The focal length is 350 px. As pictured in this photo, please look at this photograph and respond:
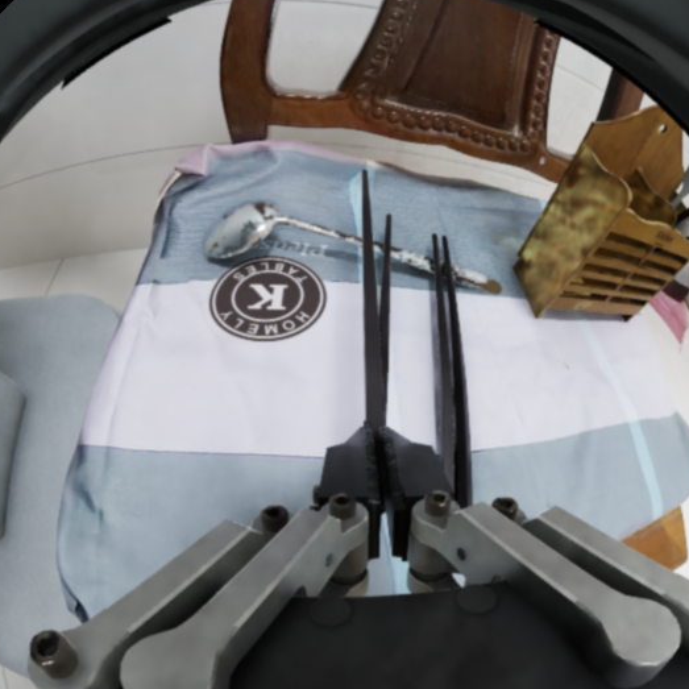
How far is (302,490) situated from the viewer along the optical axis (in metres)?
0.162

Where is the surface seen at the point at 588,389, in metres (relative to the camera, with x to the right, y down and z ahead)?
(0.195, 0.034, 0.229)

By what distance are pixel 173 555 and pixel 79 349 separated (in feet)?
1.195

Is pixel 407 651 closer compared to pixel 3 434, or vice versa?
pixel 407 651

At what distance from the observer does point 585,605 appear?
0.025 m

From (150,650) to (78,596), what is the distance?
0.585 feet

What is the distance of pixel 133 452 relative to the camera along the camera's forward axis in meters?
0.160

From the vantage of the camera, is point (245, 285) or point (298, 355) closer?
point (298, 355)

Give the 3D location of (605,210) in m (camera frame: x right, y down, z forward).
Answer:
(0.173, -0.094, 0.176)

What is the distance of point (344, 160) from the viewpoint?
1.012ft

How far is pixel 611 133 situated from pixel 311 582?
1.001ft

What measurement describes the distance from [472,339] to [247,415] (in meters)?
0.168

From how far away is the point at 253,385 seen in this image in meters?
0.194

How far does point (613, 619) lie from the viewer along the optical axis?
0.85 inches

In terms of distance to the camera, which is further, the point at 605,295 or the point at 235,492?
the point at 605,295

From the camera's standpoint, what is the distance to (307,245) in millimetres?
277

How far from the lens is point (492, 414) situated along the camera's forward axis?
21.0cm
